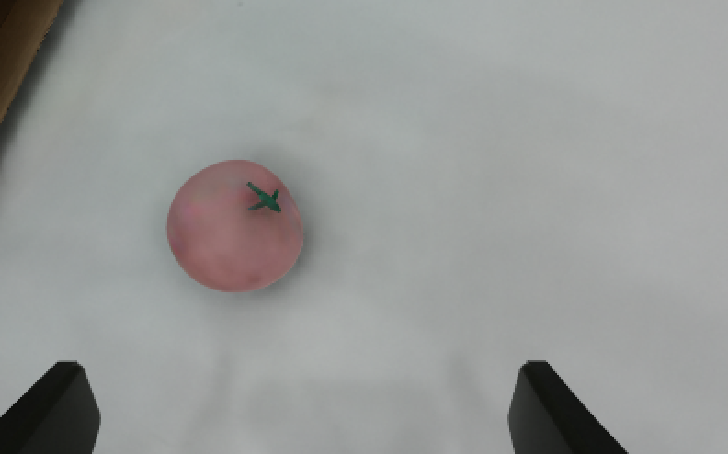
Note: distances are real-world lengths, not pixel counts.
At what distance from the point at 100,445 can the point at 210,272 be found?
102 millimetres

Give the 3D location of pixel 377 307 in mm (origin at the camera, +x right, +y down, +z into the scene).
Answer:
(6, 40, 265)

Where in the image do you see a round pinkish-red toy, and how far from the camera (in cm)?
(234,210), 21.6 cm

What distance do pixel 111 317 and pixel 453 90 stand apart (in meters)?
0.219

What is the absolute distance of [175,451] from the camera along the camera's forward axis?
243mm

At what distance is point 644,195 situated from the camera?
28.8 centimetres

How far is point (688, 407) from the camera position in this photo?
0.263 metres

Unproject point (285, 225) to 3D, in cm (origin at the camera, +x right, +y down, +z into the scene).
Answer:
(-3.6, -0.1, 23.4)

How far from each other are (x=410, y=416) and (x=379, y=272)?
2.76 inches

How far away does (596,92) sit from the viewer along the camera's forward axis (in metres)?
0.302

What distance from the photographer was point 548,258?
27.7 cm

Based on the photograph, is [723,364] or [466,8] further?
[466,8]

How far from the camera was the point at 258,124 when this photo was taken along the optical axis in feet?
0.939

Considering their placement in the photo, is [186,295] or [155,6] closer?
[186,295]

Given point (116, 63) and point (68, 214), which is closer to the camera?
point (68, 214)

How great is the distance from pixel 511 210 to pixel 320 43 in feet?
0.472

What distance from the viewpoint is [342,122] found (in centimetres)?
28.9

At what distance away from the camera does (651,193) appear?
0.289 meters
